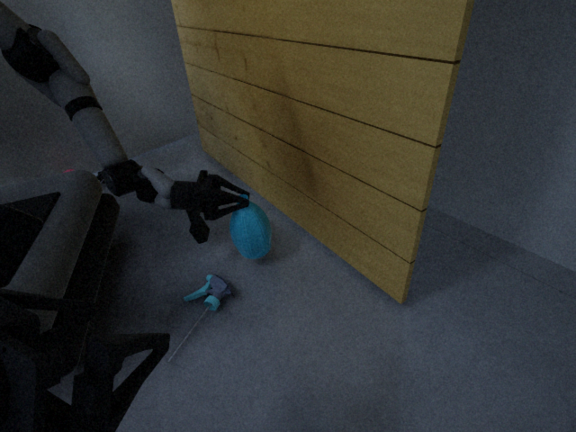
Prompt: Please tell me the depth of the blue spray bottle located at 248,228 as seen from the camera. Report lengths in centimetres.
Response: 65.8 cm

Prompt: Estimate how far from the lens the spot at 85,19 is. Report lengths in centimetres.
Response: 102.9 cm

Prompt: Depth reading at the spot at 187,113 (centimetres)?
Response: 135.1 cm

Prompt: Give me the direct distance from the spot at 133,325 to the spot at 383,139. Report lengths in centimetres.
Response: 57.8 cm

